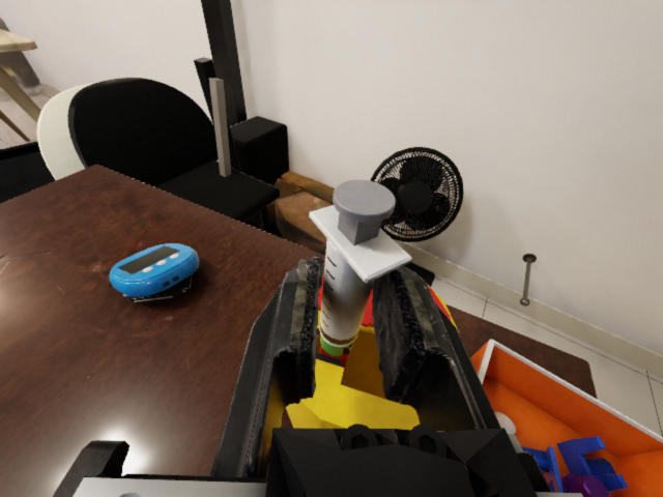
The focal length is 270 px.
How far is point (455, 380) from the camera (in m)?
0.063
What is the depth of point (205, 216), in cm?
37.9
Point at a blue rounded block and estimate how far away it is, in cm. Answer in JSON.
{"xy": [173, 270], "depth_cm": 26.3}
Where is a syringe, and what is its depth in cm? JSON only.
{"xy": [356, 268], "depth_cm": 8.1}
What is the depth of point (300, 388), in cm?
8.0
